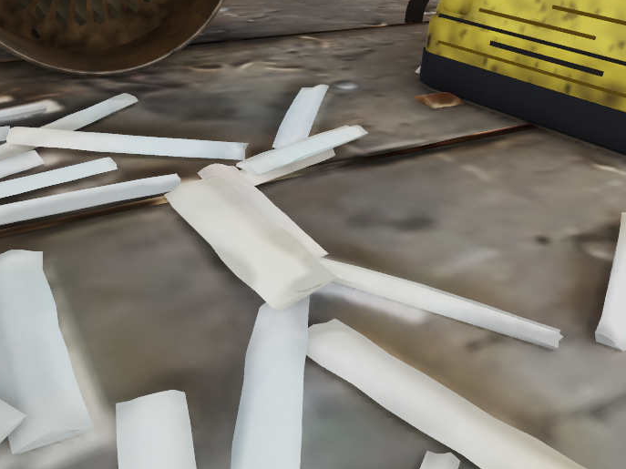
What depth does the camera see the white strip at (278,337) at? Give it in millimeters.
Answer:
139 millimetres from the camera.
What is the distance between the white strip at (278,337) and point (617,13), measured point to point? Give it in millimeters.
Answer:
Roughly 181 millimetres.
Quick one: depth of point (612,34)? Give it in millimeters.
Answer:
It's roughly 233 millimetres from the lens.
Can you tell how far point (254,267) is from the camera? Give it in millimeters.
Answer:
157 millimetres, roughly.
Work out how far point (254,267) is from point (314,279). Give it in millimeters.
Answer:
I get 16 millimetres.
